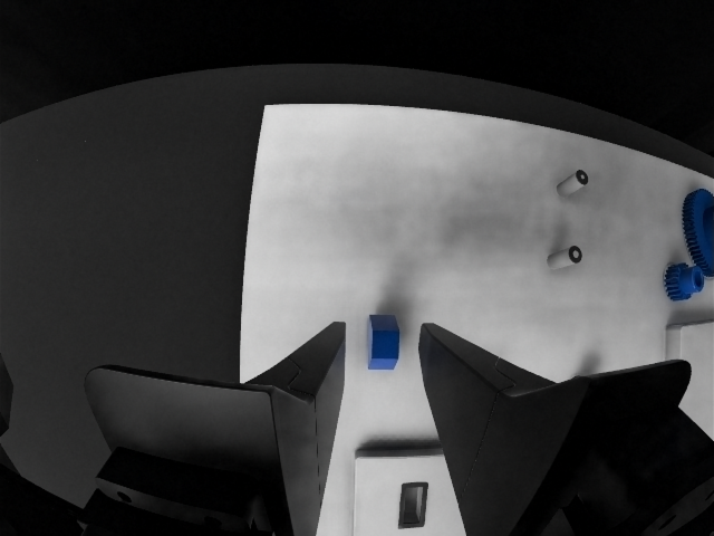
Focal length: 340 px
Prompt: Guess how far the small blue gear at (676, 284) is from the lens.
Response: Around 13.5 centimeters

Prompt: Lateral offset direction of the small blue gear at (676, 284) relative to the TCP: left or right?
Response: Right

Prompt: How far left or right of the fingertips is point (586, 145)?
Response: Right: 12.4 centimeters

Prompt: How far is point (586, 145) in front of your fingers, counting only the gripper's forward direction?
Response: Around 7.1 centimeters

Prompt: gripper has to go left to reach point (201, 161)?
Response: Yes

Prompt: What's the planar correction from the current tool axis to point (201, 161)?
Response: Left: 8.7 centimeters, then up: 6.0 centimeters

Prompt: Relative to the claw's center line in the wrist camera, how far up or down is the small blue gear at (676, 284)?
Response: Up: 0.6 centimeters

